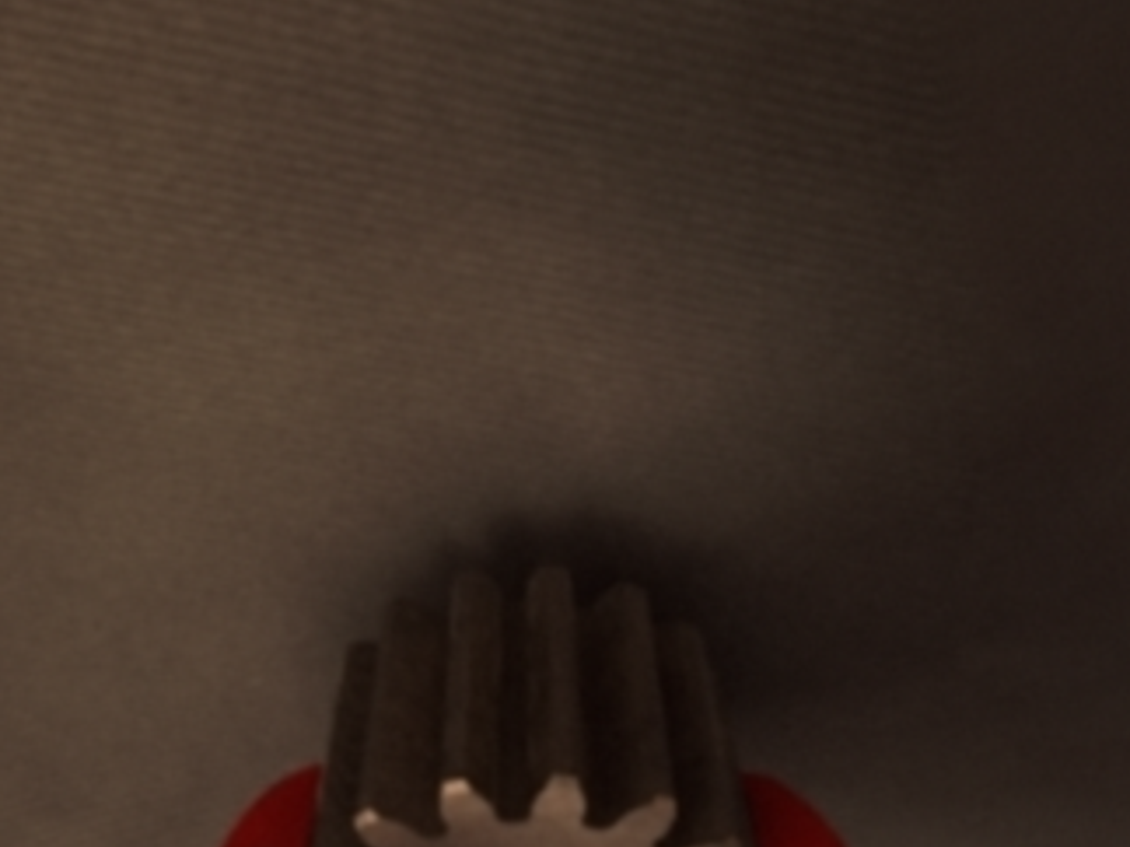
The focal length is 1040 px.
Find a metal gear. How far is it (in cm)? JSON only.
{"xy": [561, 803], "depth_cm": 8.3}
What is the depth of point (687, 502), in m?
0.108
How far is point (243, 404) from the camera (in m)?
0.100
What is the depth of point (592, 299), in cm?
9.3
